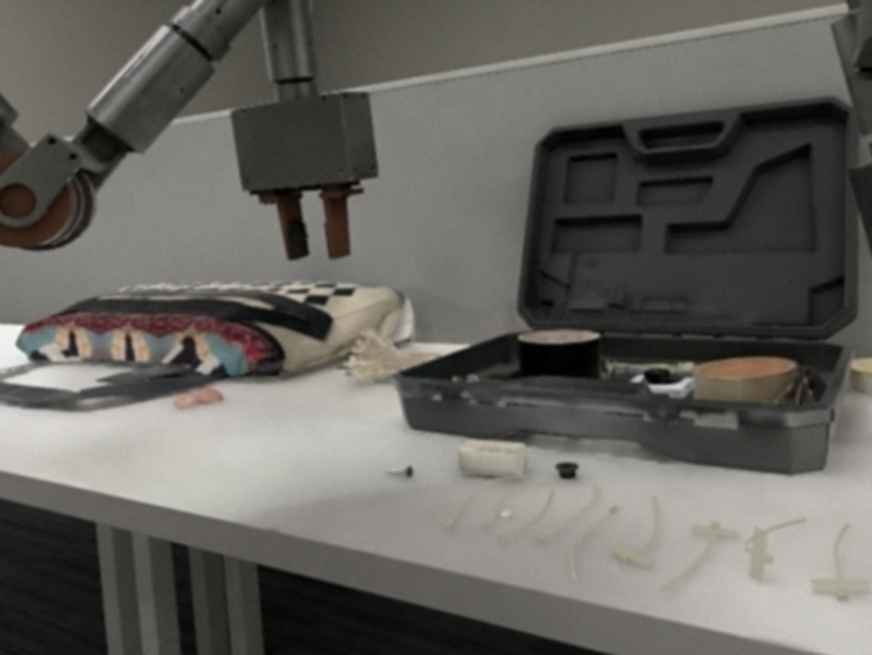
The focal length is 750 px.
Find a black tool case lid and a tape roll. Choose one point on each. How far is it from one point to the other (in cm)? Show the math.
Black tool case lid: at (649, 256), depth ~ 87.4 cm
Tape roll: at (724, 378), depth ~ 66.1 cm
Gap in the image plane ~ 10.8 cm
Depth gap = 87.4 - 66.1 = 21.3 cm
Distance = sqrt(gap in the image plane**2 + depth gap**2) = sqrt(10.8**2 + 21.3**2) = 23.9 cm
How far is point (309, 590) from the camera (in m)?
1.936
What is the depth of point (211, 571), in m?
1.620
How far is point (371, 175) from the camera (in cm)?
72.4
